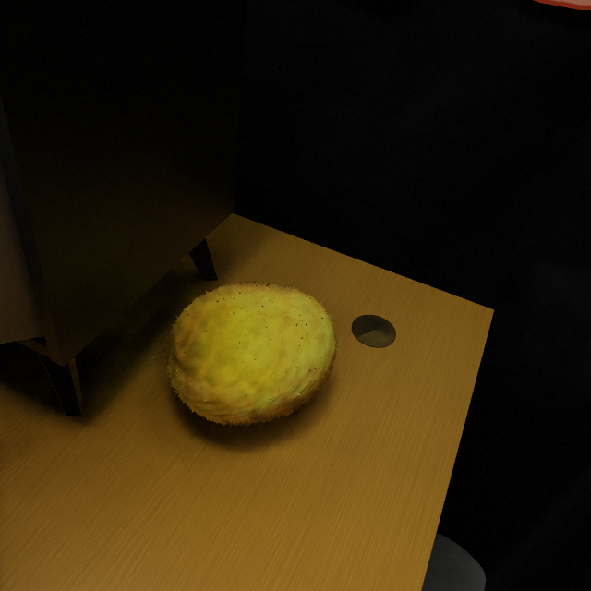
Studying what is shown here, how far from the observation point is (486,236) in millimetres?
847

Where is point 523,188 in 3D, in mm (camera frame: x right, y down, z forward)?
(332, -155, 798)

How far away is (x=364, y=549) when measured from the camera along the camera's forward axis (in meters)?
0.523

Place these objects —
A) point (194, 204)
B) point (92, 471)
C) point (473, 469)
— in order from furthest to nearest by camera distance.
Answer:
1. point (473, 469)
2. point (194, 204)
3. point (92, 471)

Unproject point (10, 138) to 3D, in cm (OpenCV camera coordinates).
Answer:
(-18.4, -10.1, 35.4)

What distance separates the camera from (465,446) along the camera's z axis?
3.622 feet

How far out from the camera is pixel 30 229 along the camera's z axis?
0.402m

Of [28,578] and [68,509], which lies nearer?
[28,578]

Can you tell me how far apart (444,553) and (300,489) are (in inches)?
35.56

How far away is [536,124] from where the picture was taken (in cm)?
76.8

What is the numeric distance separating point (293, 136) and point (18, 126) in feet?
1.983

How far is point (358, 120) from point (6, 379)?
614 mm

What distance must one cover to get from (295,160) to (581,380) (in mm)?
598

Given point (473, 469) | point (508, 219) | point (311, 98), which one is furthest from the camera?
point (473, 469)

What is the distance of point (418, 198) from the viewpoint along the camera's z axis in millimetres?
869

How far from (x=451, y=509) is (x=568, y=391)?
46.8 centimetres

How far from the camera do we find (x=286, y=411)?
57.1 centimetres

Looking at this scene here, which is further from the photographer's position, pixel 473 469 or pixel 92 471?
pixel 473 469

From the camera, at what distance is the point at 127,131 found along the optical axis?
1.511 ft

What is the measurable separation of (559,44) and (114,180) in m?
0.611

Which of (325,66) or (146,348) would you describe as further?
(325,66)

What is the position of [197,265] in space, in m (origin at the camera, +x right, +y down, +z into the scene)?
(-0.136, -0.042, 0.759)

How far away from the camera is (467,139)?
81.1 cm
